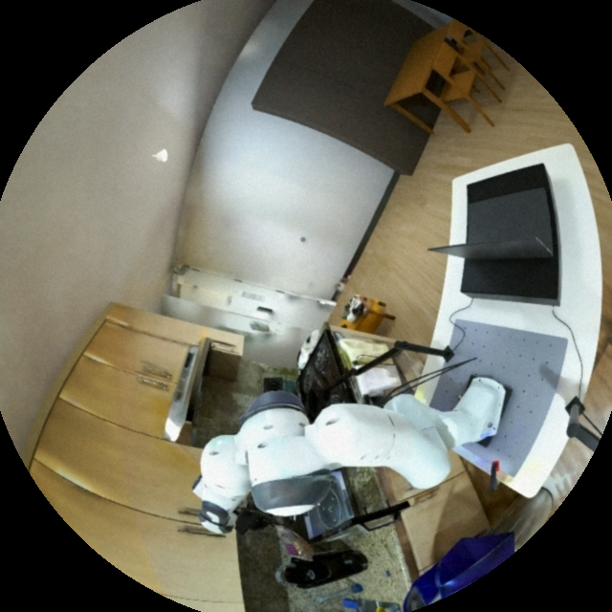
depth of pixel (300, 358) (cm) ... 177.6
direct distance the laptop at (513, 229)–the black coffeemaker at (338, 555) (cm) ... 154.9
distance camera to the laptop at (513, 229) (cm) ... 46.4
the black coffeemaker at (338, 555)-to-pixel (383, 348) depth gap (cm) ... 81.6
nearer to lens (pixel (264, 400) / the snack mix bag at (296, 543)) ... pixel (264, 400)
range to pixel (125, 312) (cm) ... 126.7
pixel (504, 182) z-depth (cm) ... 49.3
